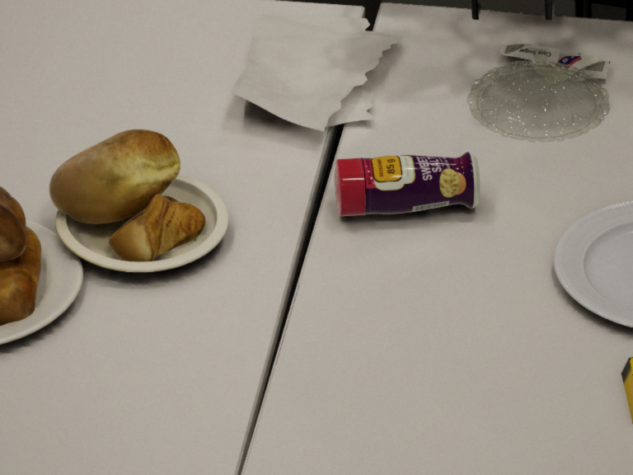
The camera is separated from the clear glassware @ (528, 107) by seven feet.
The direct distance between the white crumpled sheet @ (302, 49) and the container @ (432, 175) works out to one foot.
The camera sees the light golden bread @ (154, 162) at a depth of seven feet.
